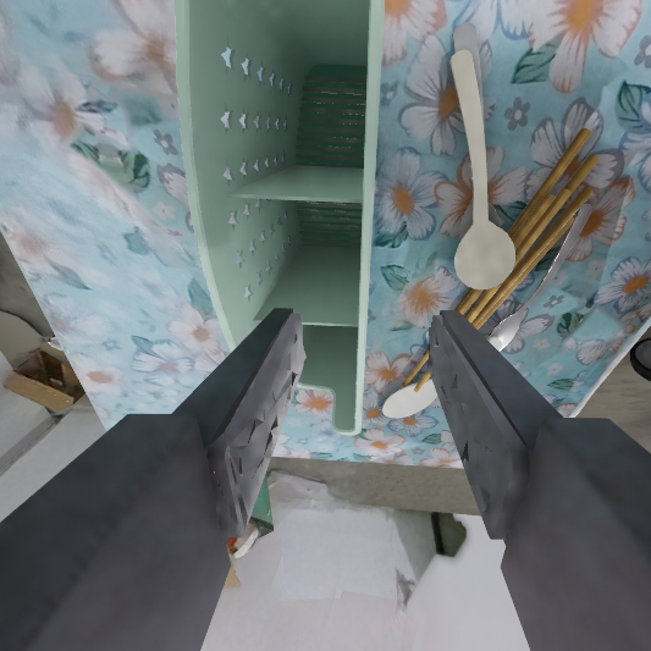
- what depth is the surface at (312, 335) at
(in mm) Reply in plain English.
- The depth at the surface at (312, 335) is 238 millimeters.
- From where the camera sits, does the small carton near (47, 390) lie nearer than the steel spoon near (506, 331)?
- no
- Camera-to-large white spoon near (393, 407) range in mm? Reply in plain English.
- In camera coordinates, the large white spoon near (393, 407) has a depth of 365 millimeters.
- Between the beige spoon near (495, 247) and the surface at (314, 110), which is further from where the shot was taken? Reply in plain English.
- Comparing the surface at (314, 110) with the beige spoon near (495, 247), the object at greater depth is the beige spoon near (495, 247).
- The surface at (345, 34): more than 62 millimeters from the lens or not?
- yes
